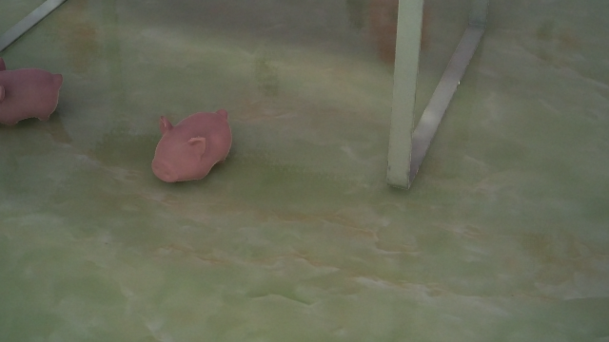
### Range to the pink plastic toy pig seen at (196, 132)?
20.4 inches.

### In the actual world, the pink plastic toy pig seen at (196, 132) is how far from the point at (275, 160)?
2.0 inches.

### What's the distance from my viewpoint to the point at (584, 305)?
17.9 inches.

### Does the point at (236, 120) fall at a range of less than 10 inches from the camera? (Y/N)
N.

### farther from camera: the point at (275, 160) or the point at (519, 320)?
The point at (275, 160).

